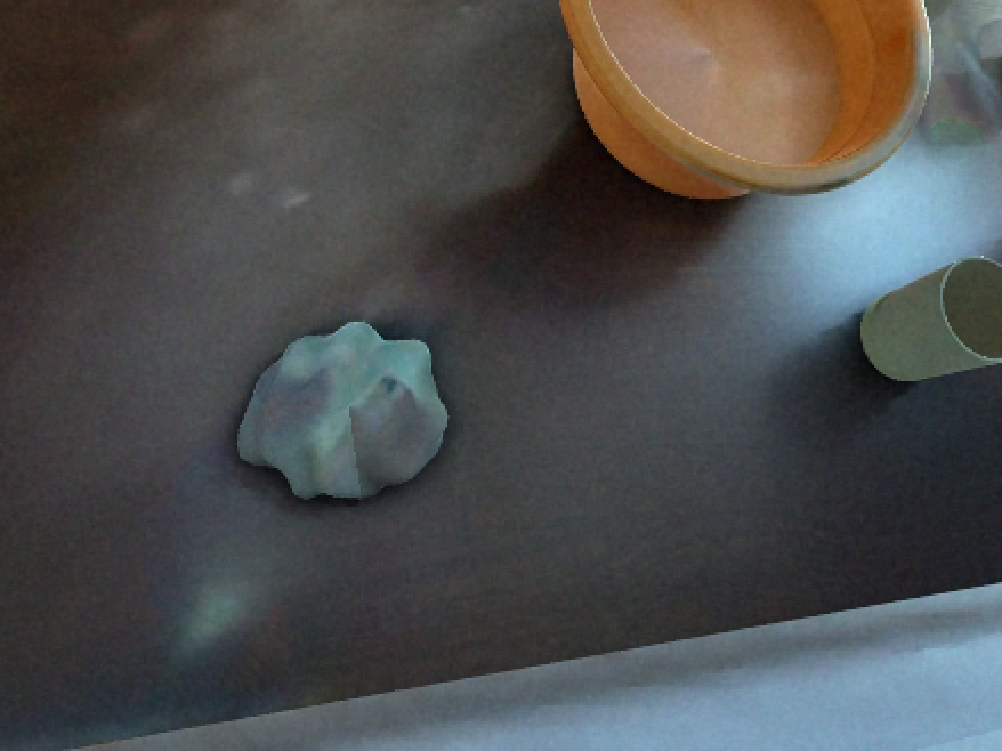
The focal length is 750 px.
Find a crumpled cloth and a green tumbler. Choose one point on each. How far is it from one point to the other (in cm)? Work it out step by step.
Crumpled cloth: pixel (370, 412), depth ≈ 48.6 cm
Green tumbler: pixel (987, 316), depth ≈ 60.5 cm
Difference across the image ≈ 47.0 cm
Depth difference = 60.5 − 48.6 = 11.9 cm
Straight-line distance = √(difference across the image² + depth difference²) = √(47.0² + 11.9²) = 48.5 cm
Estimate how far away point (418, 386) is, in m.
0.515
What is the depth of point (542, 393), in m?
0.560
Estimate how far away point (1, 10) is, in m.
0.523
